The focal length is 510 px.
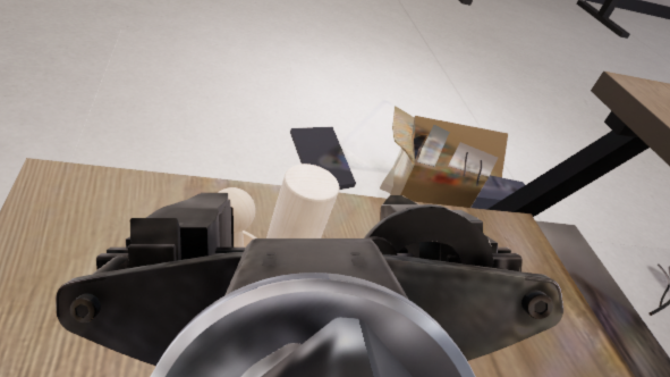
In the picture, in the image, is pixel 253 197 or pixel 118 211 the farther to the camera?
pixel 253 197

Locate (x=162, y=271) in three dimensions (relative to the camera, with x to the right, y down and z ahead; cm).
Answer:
(-3.5, 1.7, 9.9)

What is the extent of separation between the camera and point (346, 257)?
9.2cm

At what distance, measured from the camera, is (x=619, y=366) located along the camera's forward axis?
343 mm

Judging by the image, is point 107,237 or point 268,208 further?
point 268,208

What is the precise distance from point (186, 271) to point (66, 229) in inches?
9.62

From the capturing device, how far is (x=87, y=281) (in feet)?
0.324

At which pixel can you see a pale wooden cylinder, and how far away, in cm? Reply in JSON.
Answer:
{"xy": [307, 187], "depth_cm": 25.3}

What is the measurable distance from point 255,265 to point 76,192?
290 mm

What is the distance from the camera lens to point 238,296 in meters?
0.055

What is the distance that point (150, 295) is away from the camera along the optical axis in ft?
0.328

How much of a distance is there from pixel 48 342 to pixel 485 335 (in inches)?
9.05

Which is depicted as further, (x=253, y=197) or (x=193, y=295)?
(x=253, y=197)

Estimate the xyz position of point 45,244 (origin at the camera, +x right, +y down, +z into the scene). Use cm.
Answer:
(-17.1, 3.3, 29.0)

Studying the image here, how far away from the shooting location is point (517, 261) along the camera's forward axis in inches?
4.82

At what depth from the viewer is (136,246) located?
0.366 feet

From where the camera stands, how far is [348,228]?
375mm

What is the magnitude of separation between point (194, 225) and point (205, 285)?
0.070ft
